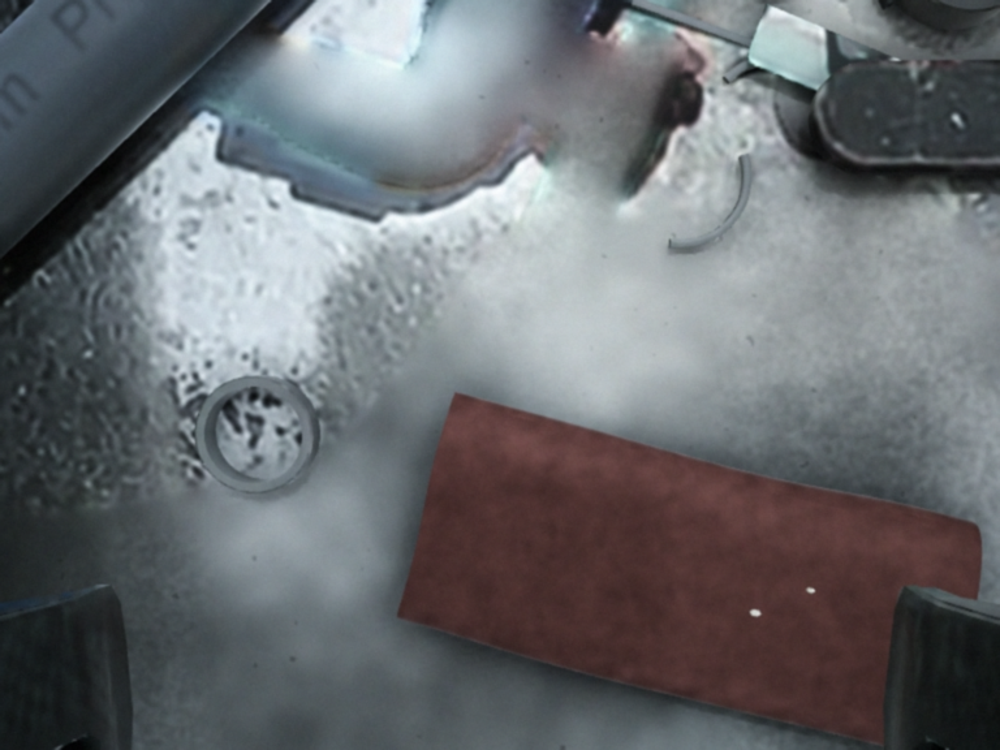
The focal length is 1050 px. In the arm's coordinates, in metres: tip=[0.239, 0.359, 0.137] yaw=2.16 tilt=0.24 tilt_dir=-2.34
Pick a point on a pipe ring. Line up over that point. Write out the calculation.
Pipe ring: at (305, 405)
Spot straight below the gripper: (529, 488)
Error right in the image: about -0.042 m
Error up in the image: about 0.013 m
Image right, in the arm's axes = (cos(yaw), sin(yaw)) = (cos(2.16), sin(2.16)) = (-0.556, 0.831)
Image up, in the arm's axes = (-sin(yaw), cos(yaw)) = (-0.831, -0.556)
Move = error right * image right + error up * image up = -0.042 * (-0.556, 0.831) + 0.013 * (-0.831, -0.556) = (0.013, -0.042) m
Goal = tip + move = (0.239, 0.359) + (0.013, -0.042) = (0.252, 0.317) m
Distance to move = sqrt(0.013^2 + (-0.042)^2) = 0.044 m
Lined up to begin with (within 0.02 m)? 0.044 >= 0.02, so no
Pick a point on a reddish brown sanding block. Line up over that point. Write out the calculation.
Reddish brown sanding block: at (755, 581)
Spot straight below the gripper: (529, 488)
Error right in the image: about 0.038 m
Error up in the image: about -0.016 m
Image right, in the arm's axes = (cos(yaw), sin(yaw)) = (cos(2.16), sin(2.16)) = (-0.556, 0.831)
Image up, in the arm's axes = (-sin(yaw), cos(yaw)) = (-0.831, -0.556)
Move = error right * image right + error up * image up = 0.038 * (-0.556, 0.831) + (-0.016) * (-0.831, -0.556) = (-0.008, 0.040) m
Goal = tip + move = (0.239, 0.359) + (-0.008, 0.040) = (0.231, 0.399) m
Distance to move = sqrt((-0.008)^2 + 0.040^2) = 0.041 m
Lined up to begin with (within 0.02 m)? 0.041 >= 0.02, so no
